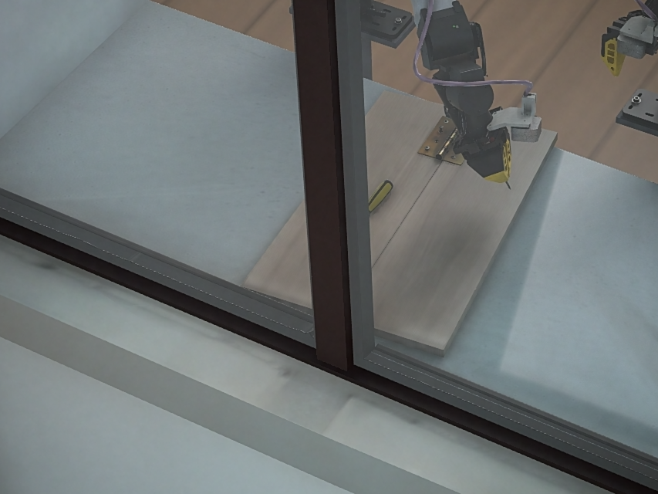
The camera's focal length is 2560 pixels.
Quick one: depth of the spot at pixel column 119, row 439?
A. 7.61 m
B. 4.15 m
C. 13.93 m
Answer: B
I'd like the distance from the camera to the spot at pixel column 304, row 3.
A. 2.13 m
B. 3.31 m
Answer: B
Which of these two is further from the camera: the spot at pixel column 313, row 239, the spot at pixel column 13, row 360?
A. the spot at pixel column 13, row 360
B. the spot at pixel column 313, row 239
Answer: A
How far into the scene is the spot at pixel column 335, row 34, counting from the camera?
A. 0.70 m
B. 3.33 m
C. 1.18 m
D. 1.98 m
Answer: B
